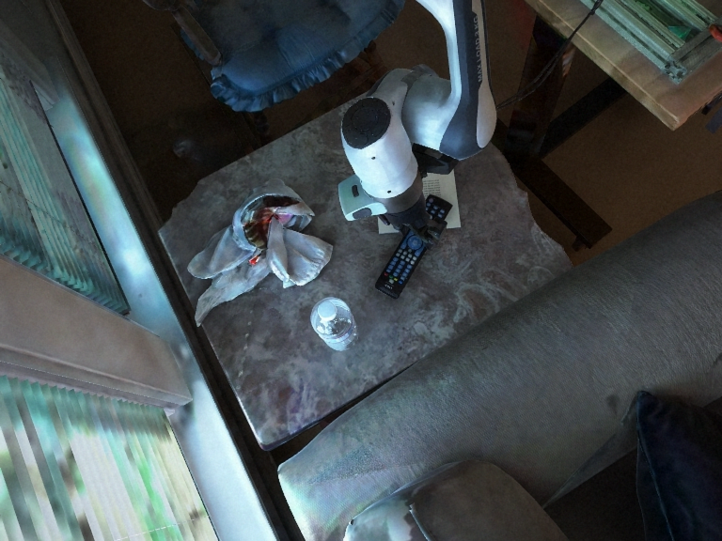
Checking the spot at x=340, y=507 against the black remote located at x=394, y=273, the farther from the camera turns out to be the black remote located at x=394, y=273.
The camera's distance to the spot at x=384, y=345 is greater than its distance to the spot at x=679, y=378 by 16.8 cm.
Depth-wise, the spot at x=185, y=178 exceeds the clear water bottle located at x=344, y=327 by 90.6 cm.
